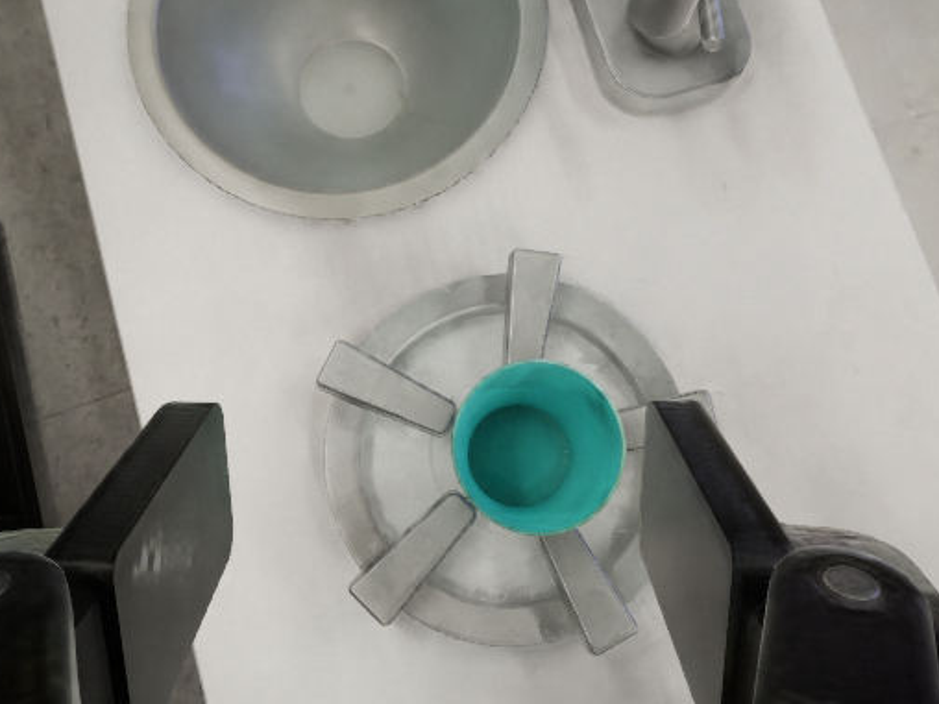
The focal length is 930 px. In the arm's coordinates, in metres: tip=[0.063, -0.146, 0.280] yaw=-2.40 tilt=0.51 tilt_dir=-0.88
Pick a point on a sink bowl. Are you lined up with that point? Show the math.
Sink bowl: pixel (283, 108)
Where the gripper would land: (432, 480)
Gap right in the picture: about -0.070 m
Gap up in the picture: about 0.168 m
Picture right, in the arm's axes = (cos(yaw), sin(yaw)) = (cos(-2.40), sin(-2.40)) = (-0.737, -0.675)
Picture up, in the arm's axes = (-sin(yaw), cos(yaw)) = (0.675, -0.737)
Move = gap right * picture right + gap up * picture up = -0.070 * (-0.737, -0.675) + 0.168 * (0.675, -0.737) = (0.165, -0.077) m
New position = tip + move = (0.063, -0.146) + (0.165, -0.077) = (0.228, -0.223) m
Distance to move = sqrt(0.165^2 + (-0.077)^2) = 0.182 m
Lined up (within 0.02 m)? 0.182 >= 0.02, so no
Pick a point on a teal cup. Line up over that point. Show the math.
Teal cup: pixel (553, 420)
Where the gripper would land: (432, 480)
Gap right in the picture: about 0.042 m
Gap up in the picture: about 0.021 m
Picture right, in the arm's axes = (cos(yaw), sin(yaw)) = (cos(-2.40), sin(-2.40)) = (-0.737, -0.675)
Picture up, in the arm's axes = (-sin(yaw), cos(yaw)) = (0.675, -0.737)
Move = gap right * picture right + gap up * picture up = 0.042 * (-0.737, -0.675) + 0.021 * (0.675, -0.737) = (-0.017, -0.044) m
New position = tip + move = (0.063, -0.146) + (-0.017, -0.044) = (0.046, -0.190) m
Distance to move = sqrt((-0.017)^2 + (-0.044)^2) = 0.047 m
Lined up already (within 0.02 m)? 0.047 >= 0.02, so no
